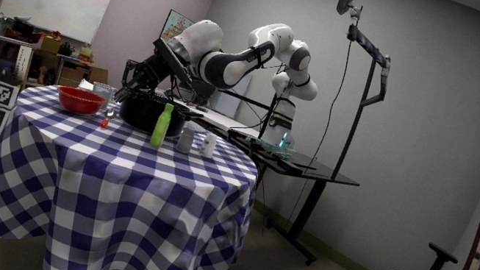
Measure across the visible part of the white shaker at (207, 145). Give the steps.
True size ≈ 7.4 cm
Edges: (204, 156), (212, 133)
Apparent size = √((212 − 204)² + (156 − 133)²) = 24 px
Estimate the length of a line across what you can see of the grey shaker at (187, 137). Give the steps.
True size ≈ 7.5 cm
Edges: (181, 152), (191, 128)
Apparent size = √((191 − 181)² + (152 − 128)²) = 26 px
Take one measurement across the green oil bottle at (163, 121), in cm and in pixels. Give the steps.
True size ≈ 12.2 cm
Edges: (154, 146), (170, 103)
Apparent size = √((170 − 154)² + (146 − 103)²) = 46 px
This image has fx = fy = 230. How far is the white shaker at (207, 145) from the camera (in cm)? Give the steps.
Depth = focal length × true size ÷ apparent size = 230 × 7.4 ÷ 24 = 70.9 cm
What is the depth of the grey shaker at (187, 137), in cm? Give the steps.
Depth = focal length × true size ÷ apparent size = 230 × 7.5 ÷ 26 = 66.3 cm
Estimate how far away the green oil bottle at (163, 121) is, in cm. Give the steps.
Depth = focal length × true size ÷ apparent size = 230 × 12.2 ÷ 46 = 61.0 cm
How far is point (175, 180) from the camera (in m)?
0.439
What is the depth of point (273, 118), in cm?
113.7
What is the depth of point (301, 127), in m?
2.053
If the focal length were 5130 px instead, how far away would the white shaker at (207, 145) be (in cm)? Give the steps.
Depth = focal length × true size ÷ apparent size = 5130 × 7.4 ÷ 24 = 1581.8 cm
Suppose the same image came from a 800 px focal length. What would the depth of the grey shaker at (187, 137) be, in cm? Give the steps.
Depth = focal length × true size ÷ apparent size = 800 × 7.5 ÷ 26 = 230.8 cm
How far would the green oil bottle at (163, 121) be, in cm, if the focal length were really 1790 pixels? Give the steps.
Depth = focal length × true size ÷ apparent size = 1790 × 12.2 ÷ 46 = 474.7 cm
